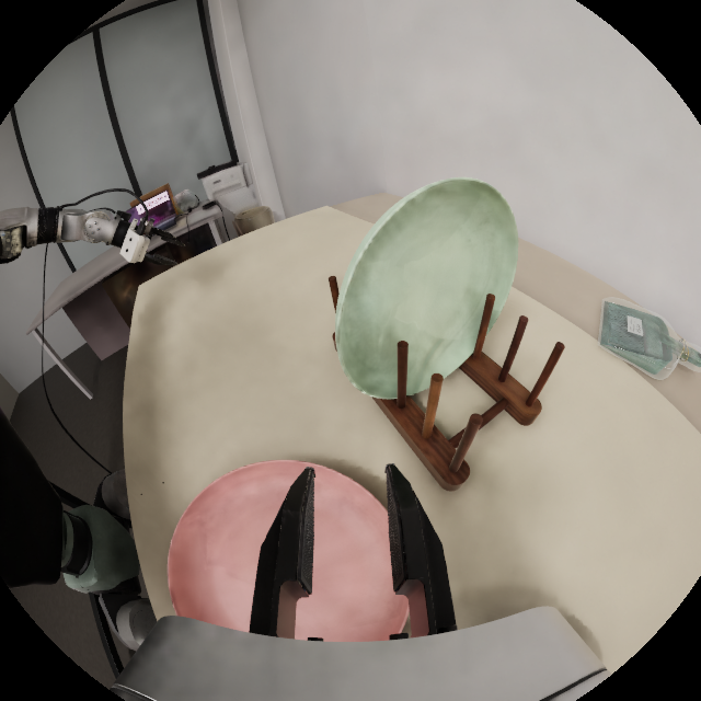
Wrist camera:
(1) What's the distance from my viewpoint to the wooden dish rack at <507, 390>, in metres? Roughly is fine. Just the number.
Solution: 0.25
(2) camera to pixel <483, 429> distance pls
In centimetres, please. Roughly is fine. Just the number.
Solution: 24
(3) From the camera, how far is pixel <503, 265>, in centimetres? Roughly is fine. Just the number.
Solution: 24
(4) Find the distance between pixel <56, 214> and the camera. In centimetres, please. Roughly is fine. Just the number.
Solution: 25
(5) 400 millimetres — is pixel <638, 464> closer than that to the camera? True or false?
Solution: true
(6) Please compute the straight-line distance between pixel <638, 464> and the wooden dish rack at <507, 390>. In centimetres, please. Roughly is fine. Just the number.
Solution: 18
